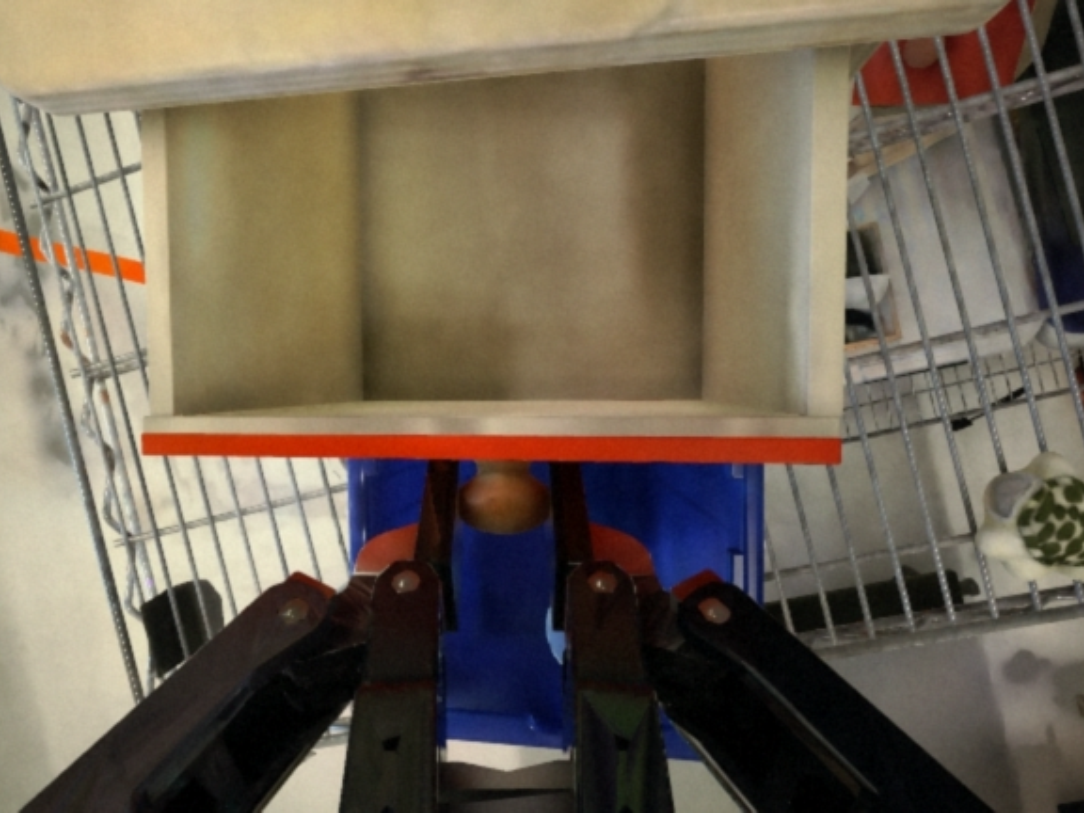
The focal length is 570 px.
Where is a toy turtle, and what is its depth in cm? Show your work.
Pixel: (1049, 497)
Endpoints: (1042, 451), (1046, 575)
Size in the image = √((1046 - 1042)² + (575 - 451)²) = 124 px
Real size ≈ 5.9 cm
Depth = focal length · real size / size in the image = 570 · 5.9 / 124 = 27.1 cm
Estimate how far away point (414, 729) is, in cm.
7.7
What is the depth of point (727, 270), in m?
0.137
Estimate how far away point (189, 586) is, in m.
0.408
